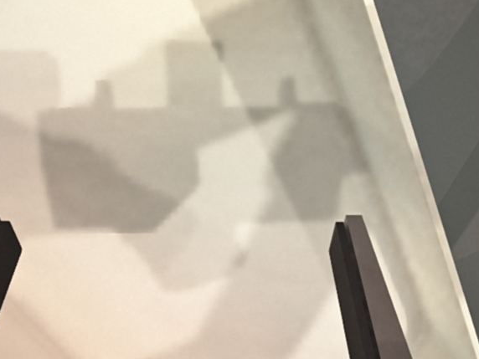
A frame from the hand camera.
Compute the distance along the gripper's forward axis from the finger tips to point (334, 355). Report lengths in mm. ~90 mm
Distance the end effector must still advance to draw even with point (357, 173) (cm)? ~12.8 cm
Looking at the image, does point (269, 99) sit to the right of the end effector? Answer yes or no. yes
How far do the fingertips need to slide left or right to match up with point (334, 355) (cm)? right 9.6 cm
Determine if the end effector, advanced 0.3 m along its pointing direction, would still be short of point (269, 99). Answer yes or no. no
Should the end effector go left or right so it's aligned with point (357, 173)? right
